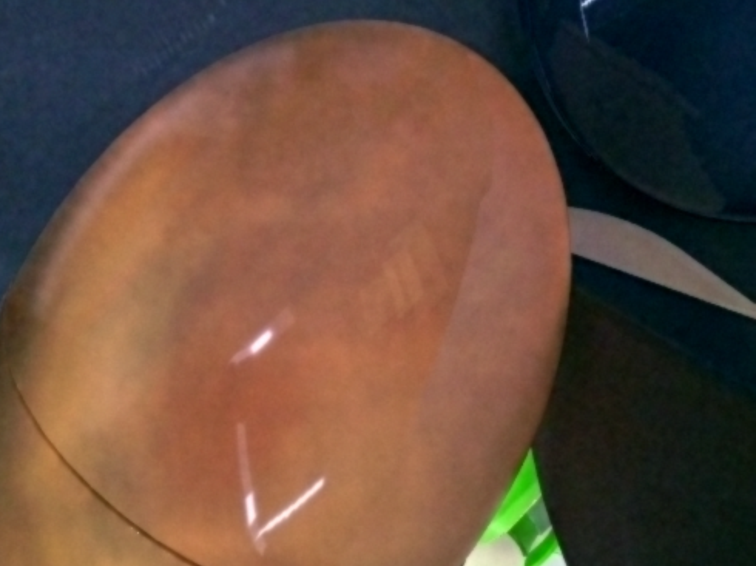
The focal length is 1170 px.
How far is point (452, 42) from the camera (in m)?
0.081
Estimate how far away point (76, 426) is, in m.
0.077
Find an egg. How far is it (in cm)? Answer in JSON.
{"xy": [381, 236], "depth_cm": 7.1}
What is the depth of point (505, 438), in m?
0.079
